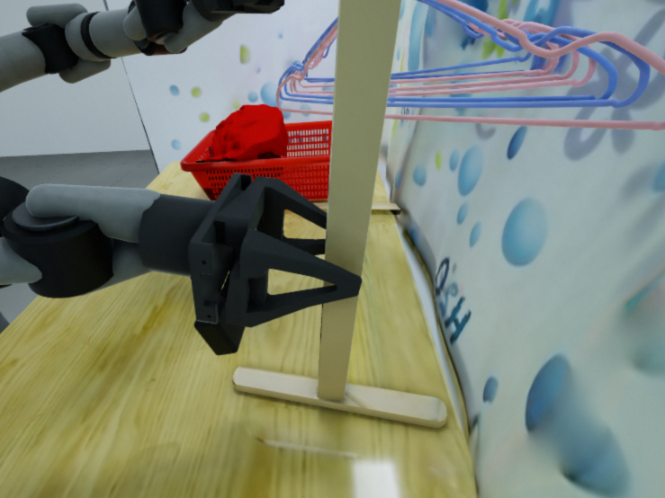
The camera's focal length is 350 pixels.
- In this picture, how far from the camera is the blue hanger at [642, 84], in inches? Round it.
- roughly 9 inches
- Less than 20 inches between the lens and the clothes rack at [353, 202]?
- yes
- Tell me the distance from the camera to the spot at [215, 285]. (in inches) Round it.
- roughly 9 inches
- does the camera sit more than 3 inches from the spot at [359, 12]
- yes
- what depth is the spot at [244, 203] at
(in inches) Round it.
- roughly 9 inches
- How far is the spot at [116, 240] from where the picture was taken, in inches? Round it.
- roughly 9 inches
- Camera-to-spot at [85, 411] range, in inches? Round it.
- roughly 14 inches
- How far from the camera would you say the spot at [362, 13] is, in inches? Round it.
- roughly 6 inches
